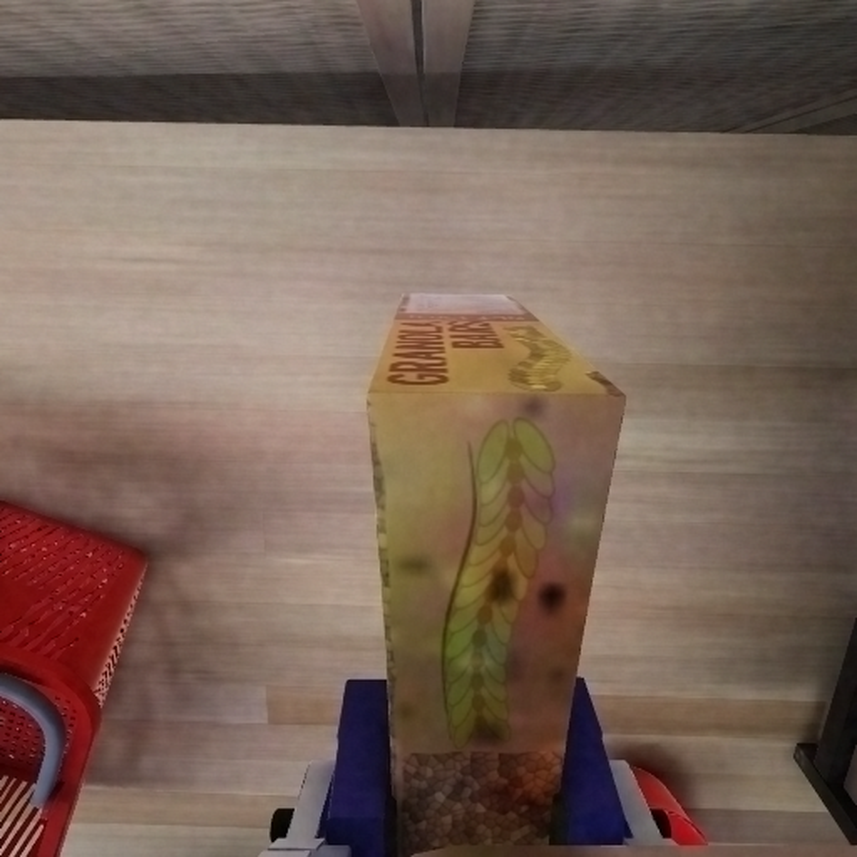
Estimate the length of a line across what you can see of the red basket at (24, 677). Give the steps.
Physical span ≈ 17.0 cm
Edges: (73, 525), (73, 815)
Span in the image = 815 - 525 = 290 px
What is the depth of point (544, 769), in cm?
10.1
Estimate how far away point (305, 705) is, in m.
0.45
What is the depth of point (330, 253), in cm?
35.0
